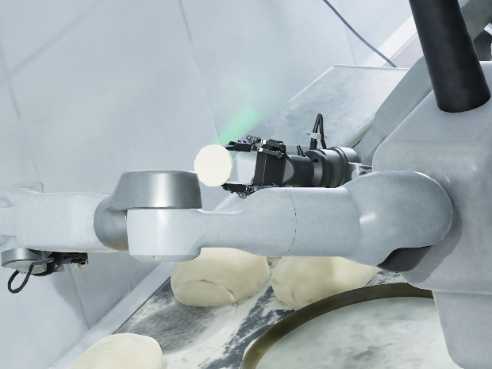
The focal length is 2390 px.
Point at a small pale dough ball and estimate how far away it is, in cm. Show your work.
Location: (212, 157)
Opposite edges: (213, 144), (213, 186)
Size in the image = 186 - 144 = 42 px
Physical size: about 6.4 cm
Depth = focal length * physical size / size in the image = 2390 * 6.4 / 42 = 364.2 cm
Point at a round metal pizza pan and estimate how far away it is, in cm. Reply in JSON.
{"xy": [313, 368], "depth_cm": 383.4}
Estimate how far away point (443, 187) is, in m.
3.122
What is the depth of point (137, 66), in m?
4.217
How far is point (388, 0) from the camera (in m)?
4.968
